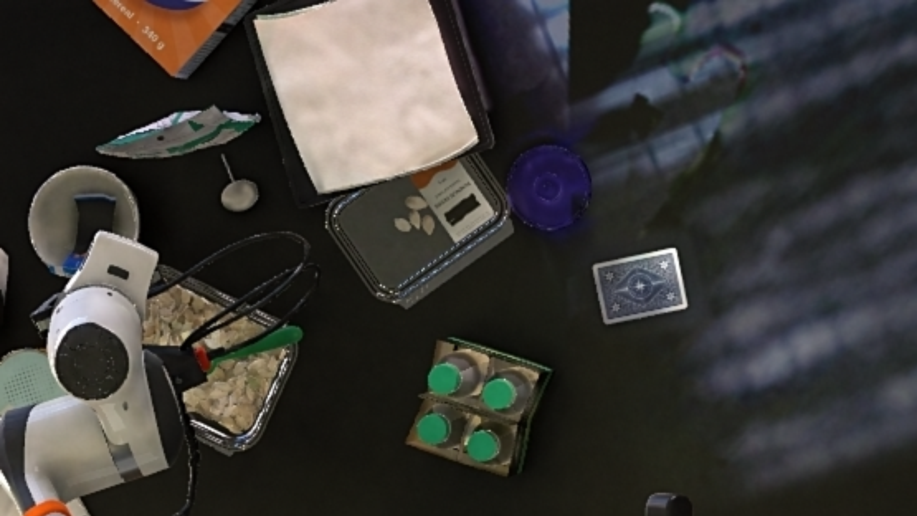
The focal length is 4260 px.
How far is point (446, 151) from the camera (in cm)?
426.8
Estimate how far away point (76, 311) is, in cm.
397.6
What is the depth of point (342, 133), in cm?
428.4
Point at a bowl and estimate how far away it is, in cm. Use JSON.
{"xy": [61, 207], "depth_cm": 439.1}
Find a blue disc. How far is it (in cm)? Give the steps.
Location: (559, 194)
Edges: (549, 144), (549, 229)
Span in the image = 229 − 144 = 85 px
Actual span ≈ 8.7 cm
Distance = focal length × actual span ÷ span in the image = 4260 × 8.7 ÷ 85 = 436.0 cm
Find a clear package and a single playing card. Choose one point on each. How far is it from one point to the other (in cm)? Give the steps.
Clear package: at (466, 194), depth ≈ 435.4 cm
Single playing card: at (617, 285), depth ≈ 434.6 cm
Gap across the image ≈ 18.0 cm
Depth gap = 435.4 − 434.6 = 0.8 cm
Total distance = √(gap across the image² + depth gap²) = √(18.0² + 0.8²) = 18.0 cm
